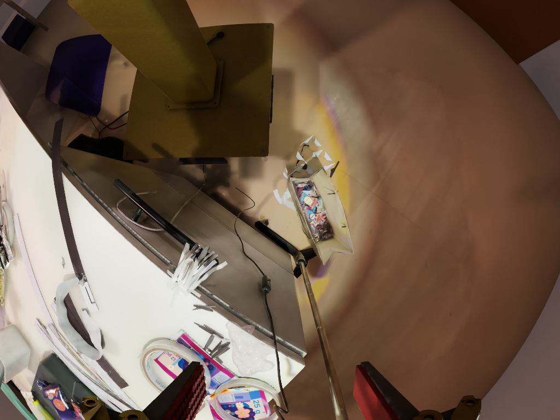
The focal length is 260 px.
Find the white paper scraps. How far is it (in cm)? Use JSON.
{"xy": [190, 275], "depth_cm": 26.2}
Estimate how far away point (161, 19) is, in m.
0.34
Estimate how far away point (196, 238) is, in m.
0.44
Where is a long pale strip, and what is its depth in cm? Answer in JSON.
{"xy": [27, 260], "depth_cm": 26.3}
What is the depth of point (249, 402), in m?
0.26
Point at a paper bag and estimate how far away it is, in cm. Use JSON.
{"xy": [337, 223], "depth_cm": 81.9}
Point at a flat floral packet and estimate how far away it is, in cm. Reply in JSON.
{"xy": [213, 366], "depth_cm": 26.2}
